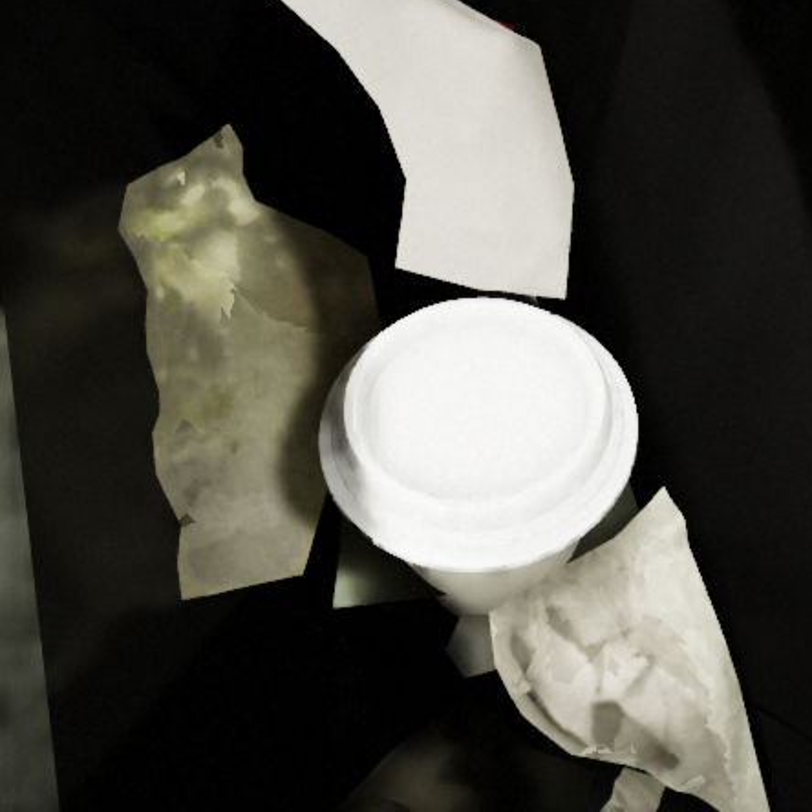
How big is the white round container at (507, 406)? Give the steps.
Actual size ≈ 8.7 cm
Opposite edges: (382, 548), (576, 325)
Size in the image = √((576 - 382)² + (548 - 325)²) = 296 px
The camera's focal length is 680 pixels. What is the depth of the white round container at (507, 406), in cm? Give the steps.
Distance = focal length × actual size / size in the image = 680 × 8.7 / 296 = 20.0 cm
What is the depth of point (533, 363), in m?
0.212
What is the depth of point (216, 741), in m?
0.234
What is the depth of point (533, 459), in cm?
18.9
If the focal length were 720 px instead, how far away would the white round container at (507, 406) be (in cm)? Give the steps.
Distance = focal length × actual size / size in the image = 720 × 8.7 / 296 = 21.2 cm
